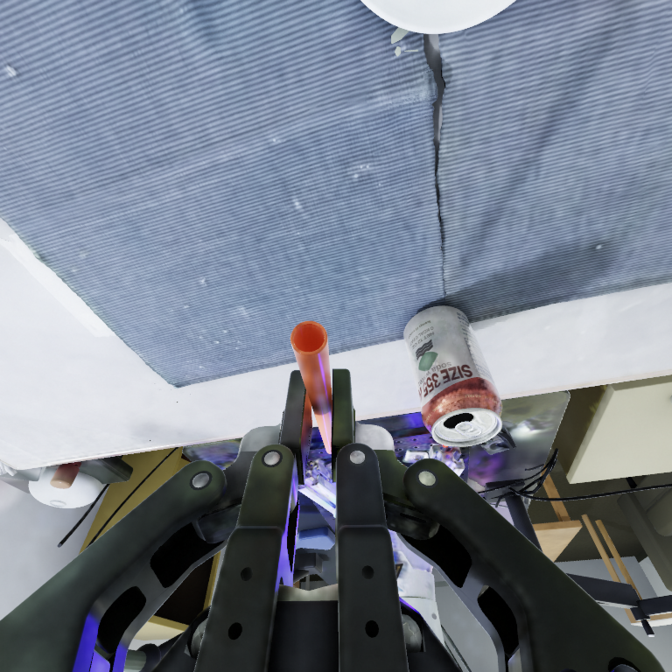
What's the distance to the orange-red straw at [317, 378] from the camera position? approx. 9.4 cm
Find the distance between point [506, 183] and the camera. approx. 26.8 cm
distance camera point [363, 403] approx. 46.8 cm
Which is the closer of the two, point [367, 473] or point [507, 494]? point [367, 473]
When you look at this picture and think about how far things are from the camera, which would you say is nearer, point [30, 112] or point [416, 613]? point [416, 613]
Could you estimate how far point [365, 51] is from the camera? approx. 21.1 cm
